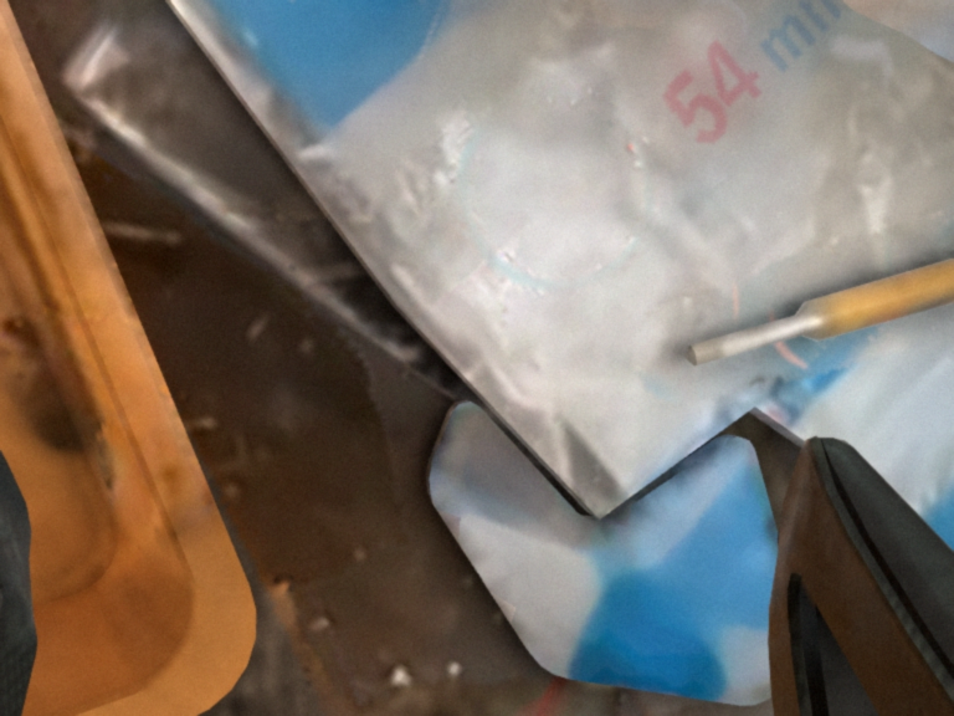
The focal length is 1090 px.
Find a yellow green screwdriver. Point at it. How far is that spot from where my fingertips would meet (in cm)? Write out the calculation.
Where the fingertips would meet: pixel (392, 490), depth ≈ 10.4 cm
Yellow green screwdriver: pixel (836, 313), depth ≈ 28.1 cm
Forward = object depth - fingertip depth = 28.1 - 10.4 = 17.7 cm
Right of the fingertips ≈ 10.1 cm
Down from the fingertips ≈ -2.4 cm
Straight-line distance = sqrt(forward^2 + right^2 + down^2) = sqrt(17.7^2 + 10.1^2 + (-2.4)^2) = 20.5 cm
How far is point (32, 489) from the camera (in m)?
0.274
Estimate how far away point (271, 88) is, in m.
0.273
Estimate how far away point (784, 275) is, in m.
0.296
